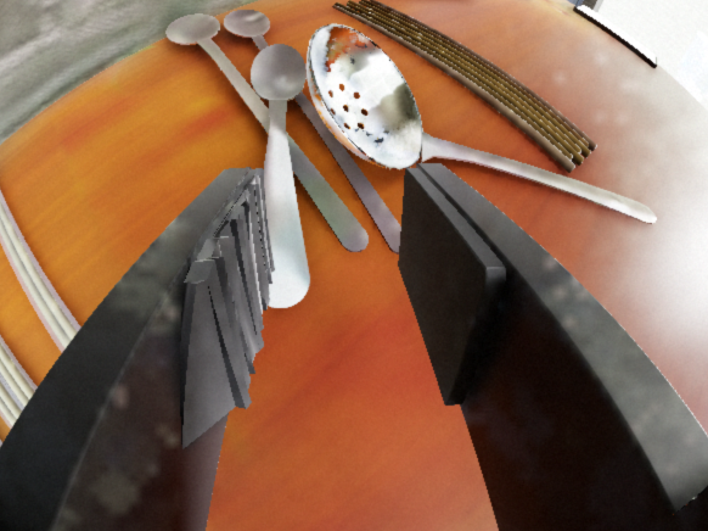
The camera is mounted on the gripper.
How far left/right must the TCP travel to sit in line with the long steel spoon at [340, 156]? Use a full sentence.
I need to move sideways to line up with the long steel spoon at [340, 156], and the move is 0.2 inches right.
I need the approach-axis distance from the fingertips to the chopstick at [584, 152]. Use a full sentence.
The along-axis distance from the fingertips to the chopstick at [584, 152] works out to 3.6 inches.
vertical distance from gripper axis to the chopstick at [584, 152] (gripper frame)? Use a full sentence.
The gripper's vertical error to the chopstick at [584, 152], expressed in its own frame, is 0.3 inches up.
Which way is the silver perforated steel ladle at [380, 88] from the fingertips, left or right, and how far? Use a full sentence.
The arm's lateral step to align the jaws with the silver perforated steel ladle is 1.0 inches right.
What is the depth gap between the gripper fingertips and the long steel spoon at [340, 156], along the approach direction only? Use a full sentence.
The long steel spoon at [340, 156] lies ahead of the gripper tips, along the gripper axis, by 2.9 inches.
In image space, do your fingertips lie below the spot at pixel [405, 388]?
No.
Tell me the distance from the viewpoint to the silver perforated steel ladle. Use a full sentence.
Seen from the camera, the silver perforated steel ladle lies at a depth of 6.4 inches.
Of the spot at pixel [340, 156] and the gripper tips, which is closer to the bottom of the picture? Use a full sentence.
The gripper tips are closer to the bottom edge than the spot at pixel [340, 156].
